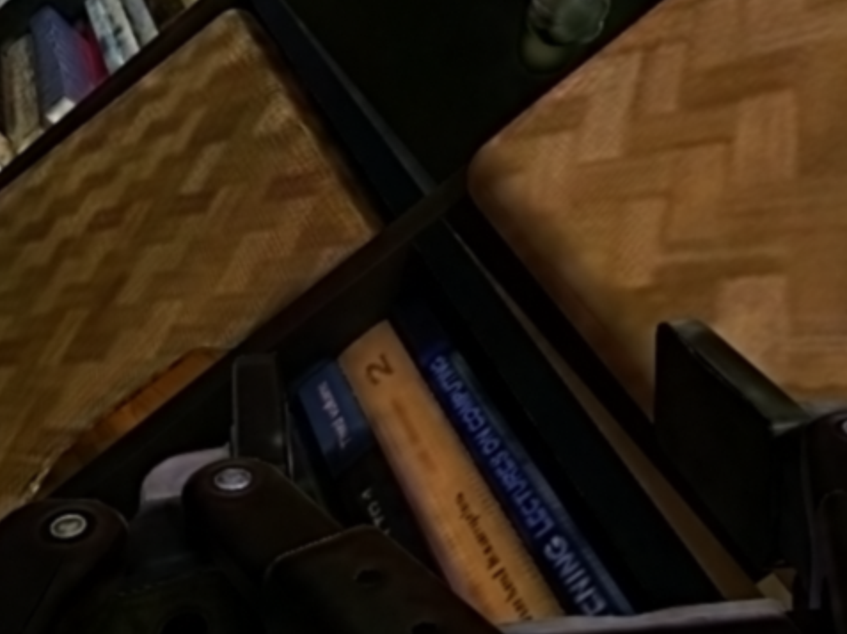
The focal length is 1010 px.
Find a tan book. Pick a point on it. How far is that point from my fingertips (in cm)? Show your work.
Where the fingertips would meet: pixel (462, 379), depth: about 16.8 cm
Tan book: pixel (412, 416), depth: about 40.1 cm
Forward = object depth - fingertip depth = 40.1 - 16.8 = 23.3 cm
Right of the fingertips: about 2.0 cm
Down from the fingertips: about 5.4 cm
Straight-line distance = sqrt(forward^2 + right^2 + down^2) = sqrt(23.3^2 + 2.0^2 + 5.4^2) = 24.0 cm
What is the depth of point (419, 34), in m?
0.778
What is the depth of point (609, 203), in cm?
34.7
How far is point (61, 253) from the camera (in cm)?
62.9
